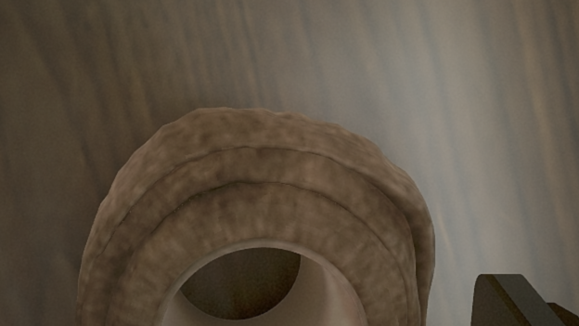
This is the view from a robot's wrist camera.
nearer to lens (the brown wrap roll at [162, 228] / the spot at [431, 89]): the brown wrap roll at [162, 228]
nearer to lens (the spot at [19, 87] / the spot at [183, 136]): the spot at [183, 136]
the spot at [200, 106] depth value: 0.206 m
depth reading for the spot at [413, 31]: 0.210 m
